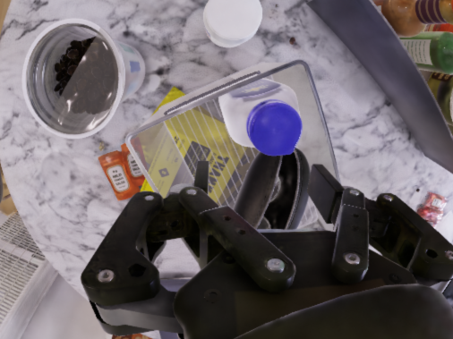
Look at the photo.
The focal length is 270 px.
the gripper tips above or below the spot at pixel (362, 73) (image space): below
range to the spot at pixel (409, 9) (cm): 17
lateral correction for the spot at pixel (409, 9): right
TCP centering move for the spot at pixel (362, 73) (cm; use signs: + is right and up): [+17, +6]
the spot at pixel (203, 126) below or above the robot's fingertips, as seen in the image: above
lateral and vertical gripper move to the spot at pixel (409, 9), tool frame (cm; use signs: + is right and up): [+15, +13]
